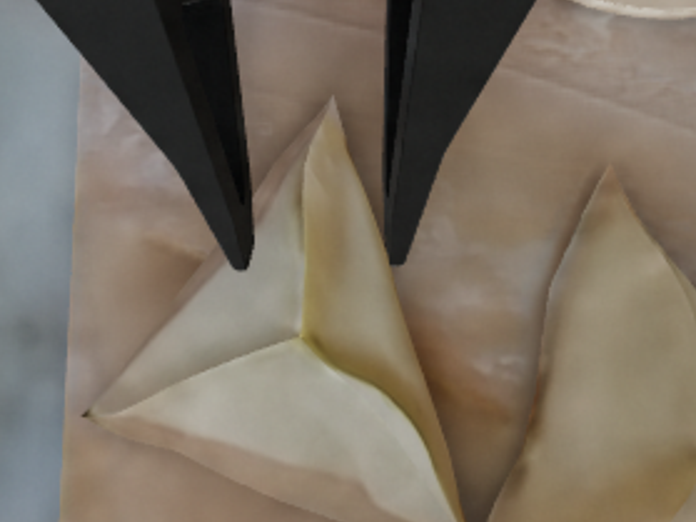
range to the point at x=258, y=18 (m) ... 0.171
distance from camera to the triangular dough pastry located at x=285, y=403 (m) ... 0.137
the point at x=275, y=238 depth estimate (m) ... 0.145
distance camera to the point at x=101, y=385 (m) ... 0.148
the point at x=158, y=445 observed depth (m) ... 0.146
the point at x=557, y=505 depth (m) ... 0.137
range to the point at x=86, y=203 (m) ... 0.157
